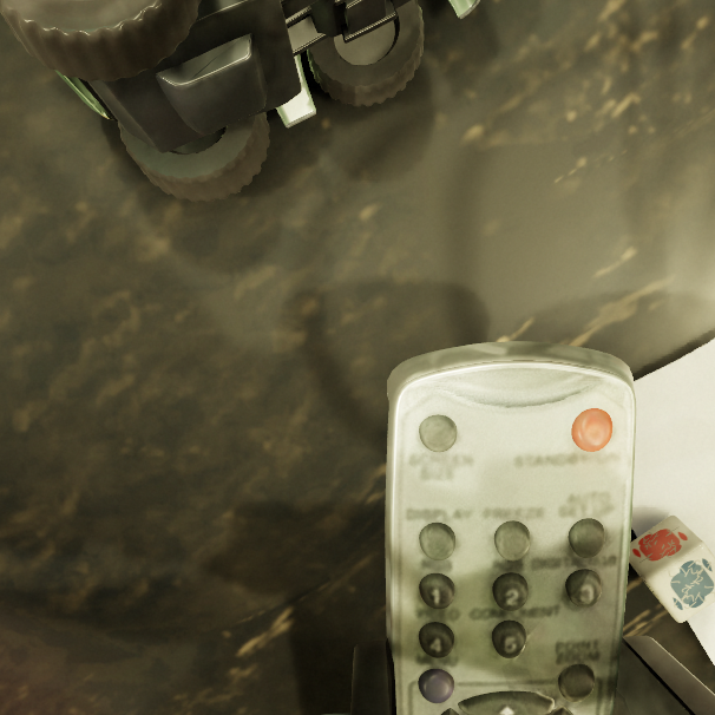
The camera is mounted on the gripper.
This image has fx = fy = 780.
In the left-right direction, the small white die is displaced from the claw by 4.9 cm right.
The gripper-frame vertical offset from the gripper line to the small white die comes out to 1.7 cm up.
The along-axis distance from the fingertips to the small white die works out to 2.0 cm.
